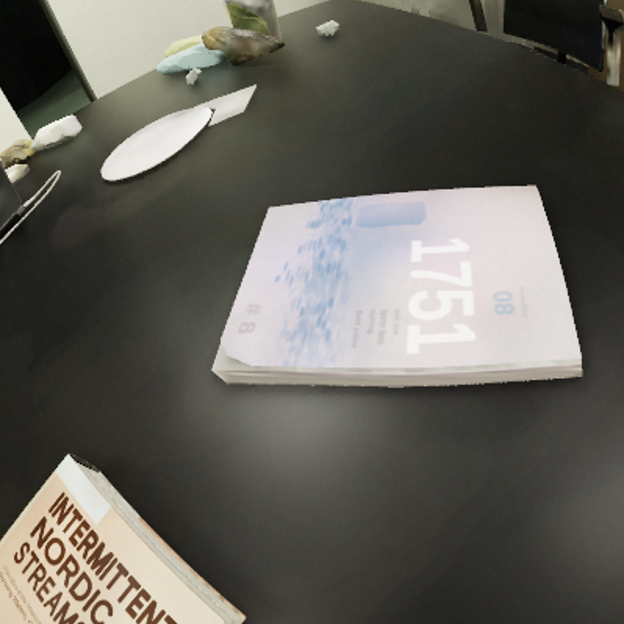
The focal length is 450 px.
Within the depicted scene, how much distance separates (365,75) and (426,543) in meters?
0.70

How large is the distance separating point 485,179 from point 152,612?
49.9 cm

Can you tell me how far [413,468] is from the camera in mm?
294

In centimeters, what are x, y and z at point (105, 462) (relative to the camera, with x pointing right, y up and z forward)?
(-18.2, -13.2, 35.5)

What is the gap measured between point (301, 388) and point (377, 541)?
0.14 meters

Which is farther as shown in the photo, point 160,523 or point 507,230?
point 507,230

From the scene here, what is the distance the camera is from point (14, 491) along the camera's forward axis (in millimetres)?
356

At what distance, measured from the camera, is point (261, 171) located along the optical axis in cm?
56.8

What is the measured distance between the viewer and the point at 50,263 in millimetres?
577

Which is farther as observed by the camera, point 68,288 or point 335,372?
point 68,288

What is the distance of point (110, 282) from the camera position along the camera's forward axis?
0.51 metres

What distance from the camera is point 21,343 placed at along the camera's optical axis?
487 millimetres

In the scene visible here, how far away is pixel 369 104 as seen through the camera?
2.035ft

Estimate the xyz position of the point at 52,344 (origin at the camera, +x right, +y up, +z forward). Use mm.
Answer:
(-303, -38, 468)

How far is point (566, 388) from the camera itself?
29.6 centimetres

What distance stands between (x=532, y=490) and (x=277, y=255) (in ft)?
0.98

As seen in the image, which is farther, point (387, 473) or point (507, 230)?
point (507, 230)

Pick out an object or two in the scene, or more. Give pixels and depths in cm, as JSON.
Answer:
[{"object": "brownish packet", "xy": [252, 44], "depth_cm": 81.9}, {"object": "chair", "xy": [582, 21], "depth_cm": 98.9}]
